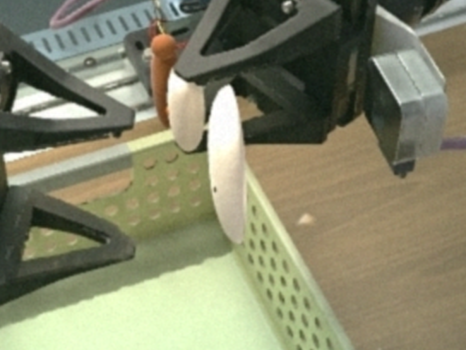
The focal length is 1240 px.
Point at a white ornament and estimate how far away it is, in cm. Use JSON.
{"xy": [223, 172], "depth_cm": 55.5}
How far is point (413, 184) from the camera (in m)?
0.87
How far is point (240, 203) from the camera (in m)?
0.56
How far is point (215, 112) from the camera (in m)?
0.57
